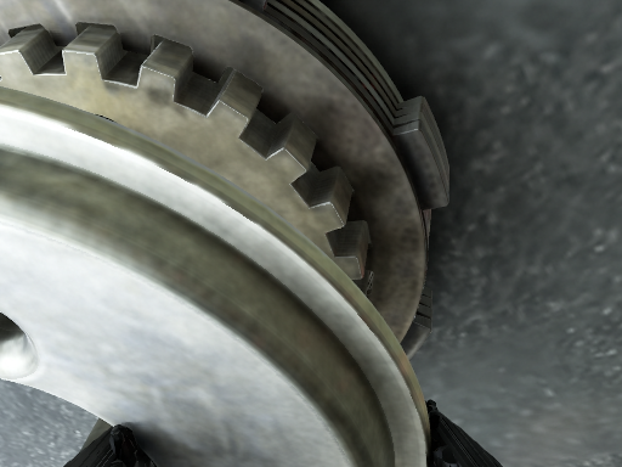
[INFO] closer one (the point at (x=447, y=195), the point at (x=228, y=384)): the point at (x=228, y=384)
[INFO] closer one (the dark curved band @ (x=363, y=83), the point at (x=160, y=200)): the point at (x=160, y=200)
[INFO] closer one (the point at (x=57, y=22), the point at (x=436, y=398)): the point at (x=57, y=22)
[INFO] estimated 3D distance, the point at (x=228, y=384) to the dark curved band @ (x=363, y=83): 5 cm
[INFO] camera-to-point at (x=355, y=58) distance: 10 cm
